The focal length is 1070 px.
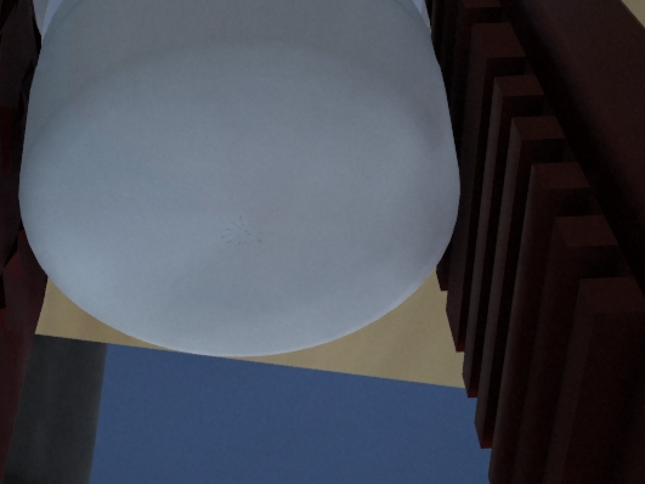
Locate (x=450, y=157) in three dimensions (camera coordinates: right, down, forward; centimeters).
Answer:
(0.7, -0.5, 6.0)

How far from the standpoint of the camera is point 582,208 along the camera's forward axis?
46 millimetres

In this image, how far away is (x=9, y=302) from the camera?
61mm

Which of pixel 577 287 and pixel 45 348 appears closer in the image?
pixel 577 287

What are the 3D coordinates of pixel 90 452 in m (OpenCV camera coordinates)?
(-0.132, 0.120, 0.605)

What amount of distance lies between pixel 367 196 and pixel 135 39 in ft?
0.051

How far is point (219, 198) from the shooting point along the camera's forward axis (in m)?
0.060

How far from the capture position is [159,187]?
0.195 feet

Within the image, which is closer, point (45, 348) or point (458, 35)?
point (458, 35)

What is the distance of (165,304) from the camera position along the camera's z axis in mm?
67

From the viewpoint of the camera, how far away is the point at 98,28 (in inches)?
2.28

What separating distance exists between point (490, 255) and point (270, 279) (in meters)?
0.015

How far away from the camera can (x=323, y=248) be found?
6.4 centimetres

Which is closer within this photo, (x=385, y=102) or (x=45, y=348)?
(x=385, y=102)

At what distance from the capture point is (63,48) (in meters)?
0.060

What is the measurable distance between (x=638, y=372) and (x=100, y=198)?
3.2 cm

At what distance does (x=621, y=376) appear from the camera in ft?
0.134

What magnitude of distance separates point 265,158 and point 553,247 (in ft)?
0.065

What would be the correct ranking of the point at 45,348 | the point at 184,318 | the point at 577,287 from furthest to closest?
the point at 45,348
the point at 184,318
the point at 577,287

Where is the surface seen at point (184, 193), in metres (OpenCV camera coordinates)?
(-0.008, -0.003, 0.060)

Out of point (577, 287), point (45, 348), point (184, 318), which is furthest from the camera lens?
point (45, 348)

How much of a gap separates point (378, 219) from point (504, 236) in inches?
0.46
